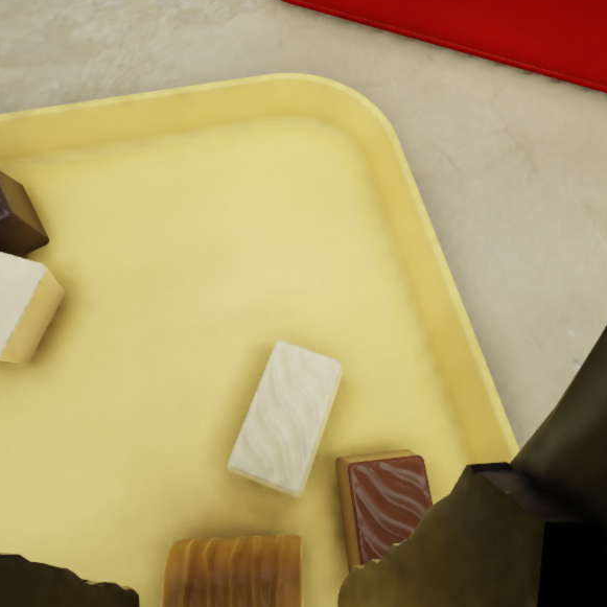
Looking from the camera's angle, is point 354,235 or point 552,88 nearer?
point 354,235

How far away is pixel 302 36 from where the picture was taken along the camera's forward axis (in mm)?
173

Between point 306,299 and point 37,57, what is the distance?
14.5 centimetres

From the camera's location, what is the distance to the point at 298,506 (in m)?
0.11

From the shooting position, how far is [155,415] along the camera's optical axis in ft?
0.38

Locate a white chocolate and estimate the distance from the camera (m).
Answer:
[293, 382], 0.105 m

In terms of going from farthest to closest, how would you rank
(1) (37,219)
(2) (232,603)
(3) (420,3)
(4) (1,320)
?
(3) (420,3), (1) (37,219), (4) (1,320), (2) (232,603)

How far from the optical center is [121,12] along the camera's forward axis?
0.17 m

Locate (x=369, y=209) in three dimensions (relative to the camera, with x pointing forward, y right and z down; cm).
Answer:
(14.0, 2.2, -3.1)

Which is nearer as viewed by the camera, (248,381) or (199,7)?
(248,381)

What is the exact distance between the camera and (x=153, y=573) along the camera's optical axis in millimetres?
101

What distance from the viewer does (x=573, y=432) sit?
18mm

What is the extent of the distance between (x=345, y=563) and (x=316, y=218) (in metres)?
0.10

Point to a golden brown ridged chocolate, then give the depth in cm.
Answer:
(244, 585), 8.8 cm

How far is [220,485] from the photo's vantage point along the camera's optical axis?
109 mm

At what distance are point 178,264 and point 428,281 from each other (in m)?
0.08

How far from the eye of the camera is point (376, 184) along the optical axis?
0.462 ft

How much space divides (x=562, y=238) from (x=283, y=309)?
0.10 m

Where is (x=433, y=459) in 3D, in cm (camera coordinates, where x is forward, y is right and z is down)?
(11.3, 3.5, 4.2)
